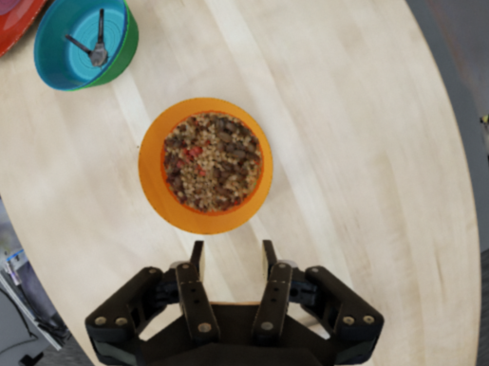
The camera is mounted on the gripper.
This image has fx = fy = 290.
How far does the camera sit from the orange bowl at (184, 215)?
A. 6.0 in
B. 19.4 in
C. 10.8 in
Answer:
C. 10.8 in
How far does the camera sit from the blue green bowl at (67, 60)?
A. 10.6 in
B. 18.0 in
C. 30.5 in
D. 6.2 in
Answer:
A. 10.6 in
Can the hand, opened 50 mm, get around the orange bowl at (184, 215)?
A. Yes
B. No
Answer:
B. No
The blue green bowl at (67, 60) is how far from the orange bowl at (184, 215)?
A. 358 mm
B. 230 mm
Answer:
B. 230 mm
